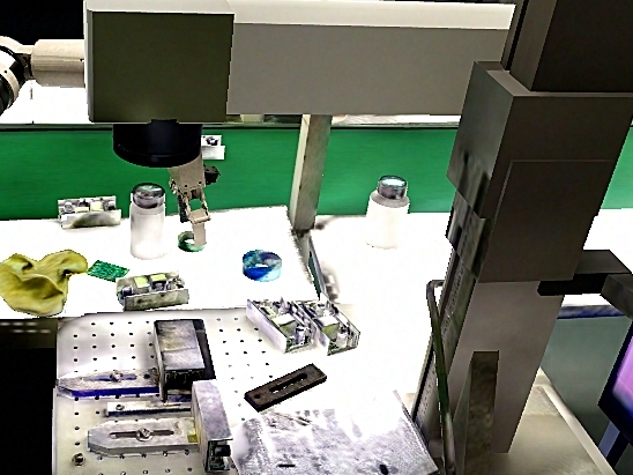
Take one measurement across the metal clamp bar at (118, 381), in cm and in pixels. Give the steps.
Physical size ≈ 12.9 cm
Endpoints: (55, 385), (158, 380)
Size in the image = √((158 − 55)² + (385 − 380)²) = 103 px
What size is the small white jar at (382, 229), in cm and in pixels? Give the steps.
Physical size ≈ 9.3 cm
Endpoints: (379, 249), (389, 198)
Size in the image = √((389 − 379)² + (249 − 198)²) = 52 px
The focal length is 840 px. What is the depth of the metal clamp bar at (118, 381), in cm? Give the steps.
Depth = focal length × physical size / size in the image = 840 × 12.9 / 103 = 105.2 cm
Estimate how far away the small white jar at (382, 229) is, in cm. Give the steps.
Depth = focal length × physical size / size in the image = 840 × 9.3 / 52 = 150.2 cm
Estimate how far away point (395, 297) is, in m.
1.329
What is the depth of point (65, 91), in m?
1.926
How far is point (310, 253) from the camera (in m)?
1.535
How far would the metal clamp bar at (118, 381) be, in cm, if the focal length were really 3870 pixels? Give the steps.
Depth = focal length × physical size / size in the image = 3870 × 12.9 / 103 = 484.7 cm
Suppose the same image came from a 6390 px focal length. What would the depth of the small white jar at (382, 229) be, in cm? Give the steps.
Depth = focal length × physical size / size in the image = 6390 × 9.3 / 52 = 1142.8 cm
